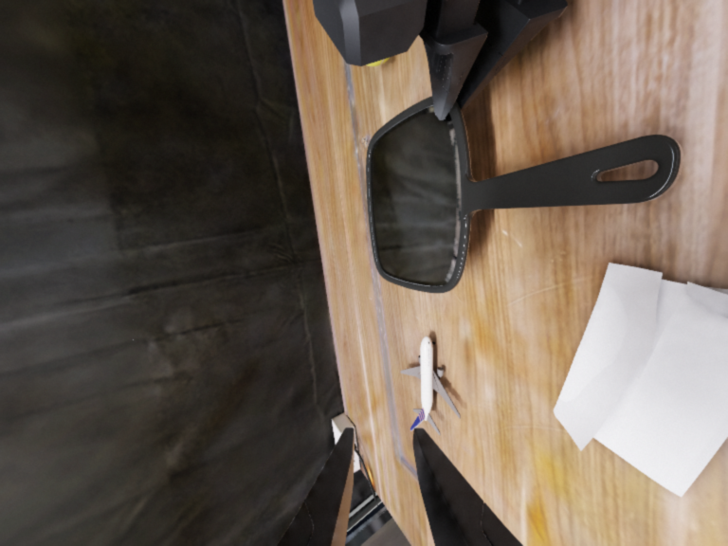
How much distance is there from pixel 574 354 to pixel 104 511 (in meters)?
0.836

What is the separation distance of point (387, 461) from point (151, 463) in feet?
1.647

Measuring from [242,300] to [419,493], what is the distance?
54.8cm

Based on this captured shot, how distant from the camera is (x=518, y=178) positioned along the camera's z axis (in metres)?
0.163

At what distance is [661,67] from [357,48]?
0.185m

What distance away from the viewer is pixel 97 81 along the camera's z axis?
1.520 feet

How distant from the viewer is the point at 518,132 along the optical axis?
0.213 m

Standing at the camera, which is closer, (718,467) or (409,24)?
(409,24)

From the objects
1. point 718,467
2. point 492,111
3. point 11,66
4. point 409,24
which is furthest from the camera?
point 11,66

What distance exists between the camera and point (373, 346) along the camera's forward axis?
0.511 metres

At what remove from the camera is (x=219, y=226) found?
55.1 cm

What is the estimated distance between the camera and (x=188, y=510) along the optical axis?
1.753 feet

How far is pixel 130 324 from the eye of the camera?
0.487 metres

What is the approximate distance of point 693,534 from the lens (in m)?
0.166

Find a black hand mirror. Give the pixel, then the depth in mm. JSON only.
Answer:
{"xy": [409, 232], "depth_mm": 267}

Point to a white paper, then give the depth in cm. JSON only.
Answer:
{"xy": [656, 409], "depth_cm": 16.2}

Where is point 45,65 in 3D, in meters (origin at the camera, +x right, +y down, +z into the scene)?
(-0.575, -0.374, 0.431)

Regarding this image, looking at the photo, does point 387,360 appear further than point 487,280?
Yes

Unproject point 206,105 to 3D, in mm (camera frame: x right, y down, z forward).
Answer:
(-366, -388, 555)
